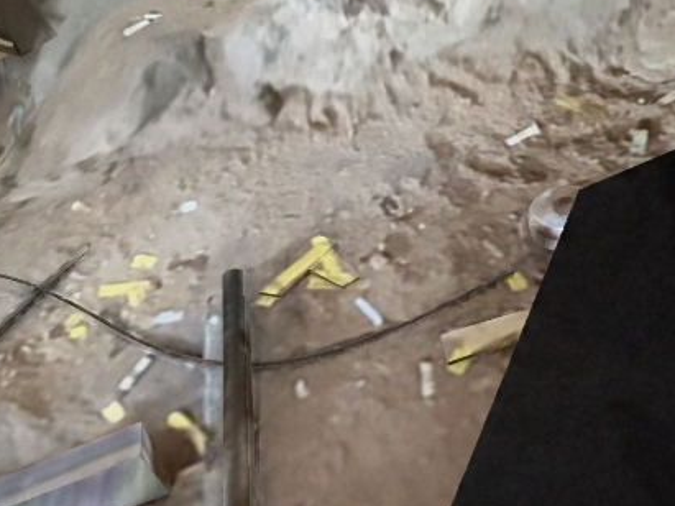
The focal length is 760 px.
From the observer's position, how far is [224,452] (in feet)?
2.138

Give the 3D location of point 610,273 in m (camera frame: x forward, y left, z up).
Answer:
(0.406, -0.150, -0.011)

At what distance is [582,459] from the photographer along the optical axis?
339 millimetres

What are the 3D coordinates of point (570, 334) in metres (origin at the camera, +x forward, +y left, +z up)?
(0.386, -0.121, -0.042)

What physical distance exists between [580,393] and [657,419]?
37 mm

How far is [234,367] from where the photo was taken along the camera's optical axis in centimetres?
70.1

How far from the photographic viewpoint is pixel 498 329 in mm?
685

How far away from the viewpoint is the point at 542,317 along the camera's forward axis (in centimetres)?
39.8

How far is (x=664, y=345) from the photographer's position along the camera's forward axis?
1.201 feet

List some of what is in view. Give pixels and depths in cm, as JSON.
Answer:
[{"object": "grey bar", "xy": [110, 472], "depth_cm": 62.4}, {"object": "tan strip", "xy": [459, 349], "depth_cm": 68.3}, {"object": "hammer", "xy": [237, 457], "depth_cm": 64.0}]

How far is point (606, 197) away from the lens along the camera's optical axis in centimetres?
44.5

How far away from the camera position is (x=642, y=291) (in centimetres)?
39.2
